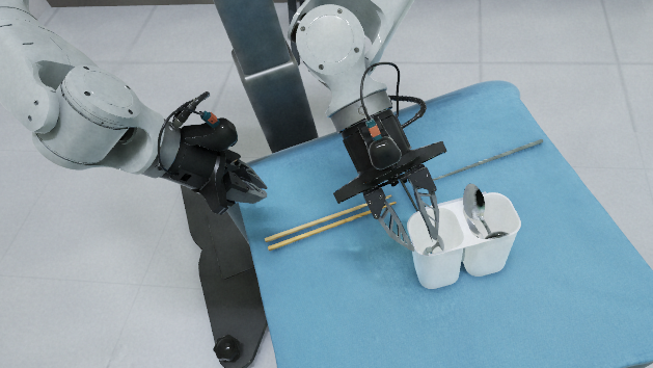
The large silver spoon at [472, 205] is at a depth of sixty-seven centimetres.
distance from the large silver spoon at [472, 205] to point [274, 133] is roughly fifty-six centimetres
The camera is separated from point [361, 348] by seventy centimetres.
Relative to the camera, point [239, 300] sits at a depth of one hundred thirty-two centimetres.
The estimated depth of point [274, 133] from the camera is one hundred nine centimetres.
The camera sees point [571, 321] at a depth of sixty-five centimetres.
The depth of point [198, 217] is one hundred fifty-two centimetres.
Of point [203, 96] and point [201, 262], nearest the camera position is point [203, 96].
